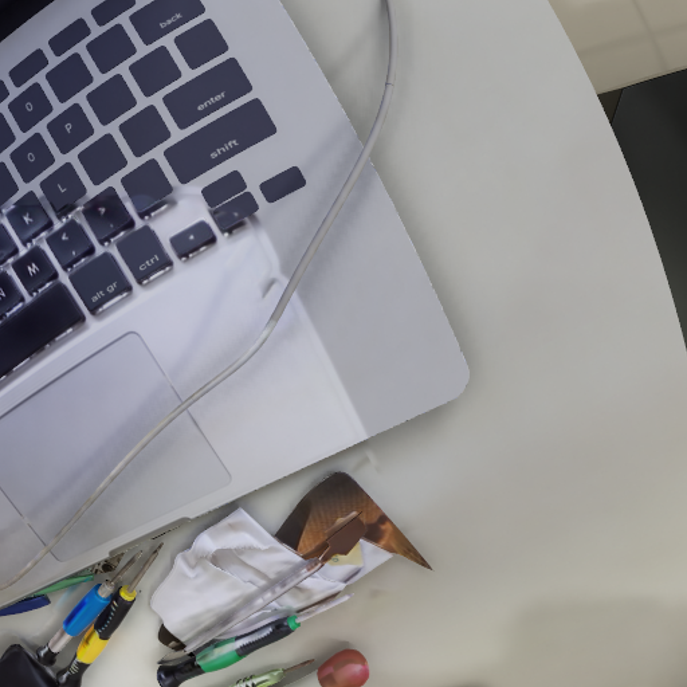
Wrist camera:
### How far away from the viewer does the spot at x=62, y=117 sit? Give it in centimeters.
19 centimeters.

### Tell me the distance from the viewpoint to the spot at x=227, y=175. Give it in centimeters.
20 centimeters.

### The spot at x=39, y=377 — depth? Give it in centimeters.
22 centimeters.

### From the camera's viewpoint, is the spot at x=287, y=588 closer in than the spot at x=85, y=399? Reply YES or NO.
NO.

